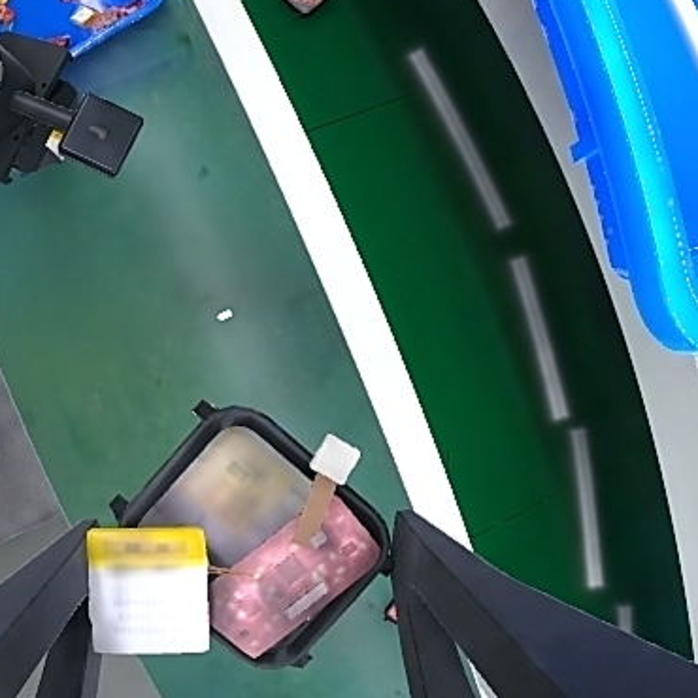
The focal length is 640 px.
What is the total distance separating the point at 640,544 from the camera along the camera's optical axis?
0.630 metres

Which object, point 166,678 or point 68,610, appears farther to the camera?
point 166,678

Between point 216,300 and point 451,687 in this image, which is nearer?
point 451,687

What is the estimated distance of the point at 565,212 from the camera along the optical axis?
1.967ft

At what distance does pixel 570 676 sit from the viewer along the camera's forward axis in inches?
2.20

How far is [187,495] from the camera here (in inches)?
4.30

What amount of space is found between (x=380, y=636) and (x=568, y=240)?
425mm

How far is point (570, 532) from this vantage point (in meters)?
0.613

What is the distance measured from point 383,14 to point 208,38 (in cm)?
17.1

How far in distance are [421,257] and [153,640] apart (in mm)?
507

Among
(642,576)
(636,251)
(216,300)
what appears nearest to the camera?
(636,251)

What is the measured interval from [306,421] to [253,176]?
0.729 ft

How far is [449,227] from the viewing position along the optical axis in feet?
1.901

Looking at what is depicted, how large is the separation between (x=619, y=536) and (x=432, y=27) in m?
0.551

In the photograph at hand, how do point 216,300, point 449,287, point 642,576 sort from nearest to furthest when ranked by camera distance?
1. point 216,300
2. point 449,287
3. point 642,576

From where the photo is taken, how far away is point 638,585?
2.075ft

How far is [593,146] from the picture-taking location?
5.08 inches

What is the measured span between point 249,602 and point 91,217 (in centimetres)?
49.4

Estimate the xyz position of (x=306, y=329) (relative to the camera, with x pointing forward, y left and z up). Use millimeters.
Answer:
(558, 37, 17)

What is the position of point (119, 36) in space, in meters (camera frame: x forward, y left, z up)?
(0.520, 0.205, 0.295)

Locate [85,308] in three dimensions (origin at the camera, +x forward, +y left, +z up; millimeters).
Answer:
(525, 230, 36)

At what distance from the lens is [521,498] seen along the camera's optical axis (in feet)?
1.973

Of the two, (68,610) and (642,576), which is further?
(642,576)
